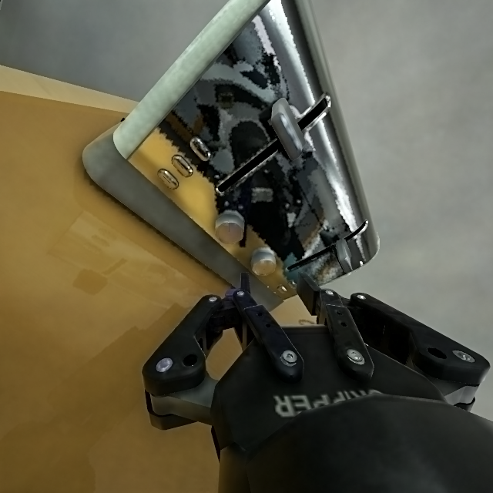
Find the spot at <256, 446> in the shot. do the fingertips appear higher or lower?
In the shot, the fingertips appear higher than the spot at <256, 446>.
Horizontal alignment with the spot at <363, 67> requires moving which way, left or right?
Easy: right.
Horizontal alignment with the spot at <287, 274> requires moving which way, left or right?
Easy: right.
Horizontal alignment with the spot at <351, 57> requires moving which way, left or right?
Easy: right.
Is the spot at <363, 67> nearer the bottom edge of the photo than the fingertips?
Nope.
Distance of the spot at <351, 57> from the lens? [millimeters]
About 316 millimeters.
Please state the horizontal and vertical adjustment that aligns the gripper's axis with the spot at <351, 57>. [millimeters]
Shift 172 millimeters right and 321 millimeters up.
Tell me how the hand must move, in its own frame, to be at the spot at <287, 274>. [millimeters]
Go 27 millimeters right, 13 millimeters down and 42 millimeters forward.
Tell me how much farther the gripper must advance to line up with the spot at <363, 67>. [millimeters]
Approximately 231 millimeters.
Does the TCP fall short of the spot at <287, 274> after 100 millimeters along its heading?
Nope
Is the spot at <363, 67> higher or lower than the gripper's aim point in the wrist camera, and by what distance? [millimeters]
A correction of 307 millimeters up.
